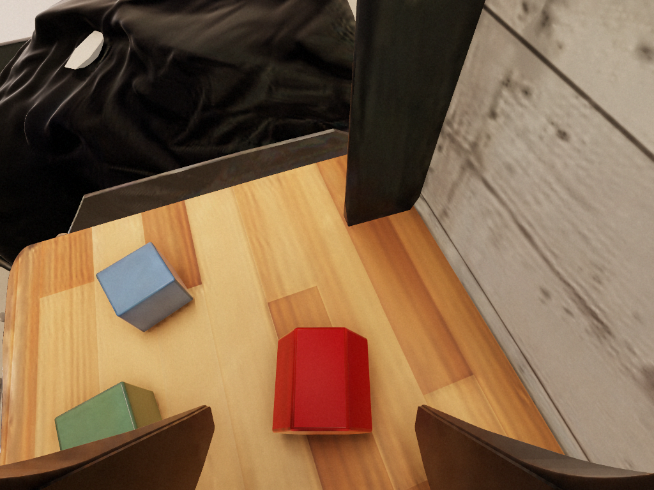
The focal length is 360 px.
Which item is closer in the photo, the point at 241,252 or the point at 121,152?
the point at 241,252

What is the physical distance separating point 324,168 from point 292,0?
24.5cm

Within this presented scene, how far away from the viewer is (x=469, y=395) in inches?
6.91

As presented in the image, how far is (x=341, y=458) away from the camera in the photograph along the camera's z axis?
0.538 ft

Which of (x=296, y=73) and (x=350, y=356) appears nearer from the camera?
(x=350, y=356)

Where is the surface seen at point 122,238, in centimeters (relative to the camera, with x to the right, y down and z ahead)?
(-12.7, -0.4, 22.5)

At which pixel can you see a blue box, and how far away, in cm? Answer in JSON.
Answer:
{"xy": [134, 281], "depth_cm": 17.8}

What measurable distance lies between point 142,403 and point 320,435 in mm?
81

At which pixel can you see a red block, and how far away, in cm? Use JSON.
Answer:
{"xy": [310, 365], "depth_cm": 14.8}

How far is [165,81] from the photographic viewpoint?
300 millimetres

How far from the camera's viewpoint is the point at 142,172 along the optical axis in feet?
1.172

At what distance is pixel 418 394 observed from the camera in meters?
0.176

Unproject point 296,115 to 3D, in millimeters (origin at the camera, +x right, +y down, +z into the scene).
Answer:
(-34, -141, 392)

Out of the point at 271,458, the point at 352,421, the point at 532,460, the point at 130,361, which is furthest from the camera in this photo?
the point at 130,361

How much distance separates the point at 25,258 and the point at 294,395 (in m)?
0.193

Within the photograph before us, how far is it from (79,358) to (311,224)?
14.4 cm

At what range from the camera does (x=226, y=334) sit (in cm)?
19.3

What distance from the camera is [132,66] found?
12.34 inches

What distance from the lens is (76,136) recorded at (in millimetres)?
305
